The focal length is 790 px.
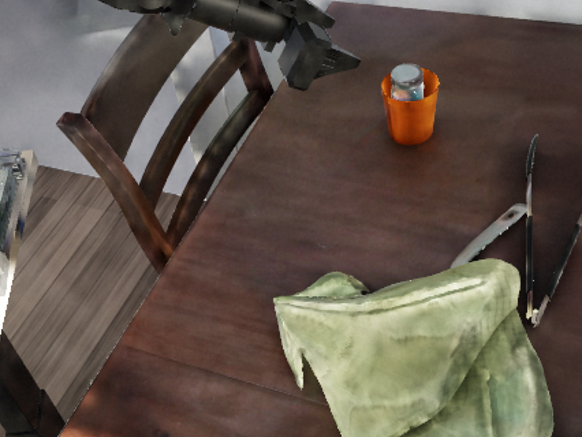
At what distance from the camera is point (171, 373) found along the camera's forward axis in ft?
2.994

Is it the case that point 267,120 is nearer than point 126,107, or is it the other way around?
point 126,107

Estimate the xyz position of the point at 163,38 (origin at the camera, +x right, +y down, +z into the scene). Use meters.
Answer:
(-0.180, -0.252, 1.119)

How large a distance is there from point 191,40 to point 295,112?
18.8cm

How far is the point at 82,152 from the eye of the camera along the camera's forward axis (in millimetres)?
966

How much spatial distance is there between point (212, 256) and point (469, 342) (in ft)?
1.207

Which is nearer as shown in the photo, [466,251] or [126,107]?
[466,251]

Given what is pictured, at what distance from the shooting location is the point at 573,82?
117.8 cm

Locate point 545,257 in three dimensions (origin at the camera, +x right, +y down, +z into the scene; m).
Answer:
(0.306, 0.048, 0.963)

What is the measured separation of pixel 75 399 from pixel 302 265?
1.016 meters

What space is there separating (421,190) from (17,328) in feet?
4.245

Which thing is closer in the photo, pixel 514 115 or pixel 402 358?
pixel 402 358

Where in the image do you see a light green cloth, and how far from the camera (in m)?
[465, 376], 0.815 m

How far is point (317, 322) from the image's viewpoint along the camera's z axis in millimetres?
861

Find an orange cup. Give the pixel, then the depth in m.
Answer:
(400,123), 1.100 m

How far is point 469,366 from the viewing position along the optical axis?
0.818 m

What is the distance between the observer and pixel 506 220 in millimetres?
1005

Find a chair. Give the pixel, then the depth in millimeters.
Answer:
(125, 103), 1036 millimeters

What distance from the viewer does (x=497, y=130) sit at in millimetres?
1128

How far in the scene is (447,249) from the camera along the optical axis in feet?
3.251
